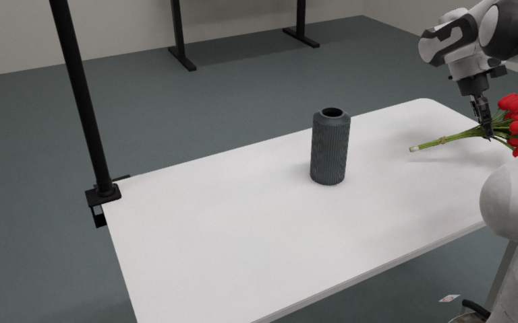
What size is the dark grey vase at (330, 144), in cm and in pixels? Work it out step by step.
Physical size ~ 20.9 cm
Edges: (328, 185), (332, 107)
Size in pixels = sqrt((332 - 328)**2 + (185 - 107)**2) = 78 px
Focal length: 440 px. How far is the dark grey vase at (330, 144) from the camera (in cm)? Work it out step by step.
Distance from the camera = focal length * physical size / size in pixels = 440 * 20.9 / 78 = 117.9 cm
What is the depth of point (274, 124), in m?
3.077
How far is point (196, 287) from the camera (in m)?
0.904
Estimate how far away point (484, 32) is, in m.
0.735
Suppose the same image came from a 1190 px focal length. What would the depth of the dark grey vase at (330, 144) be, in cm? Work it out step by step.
Distance from the camera = focal length * physical size / size in pixels = 1190 * 20.9 / 78 = 318.9 cm
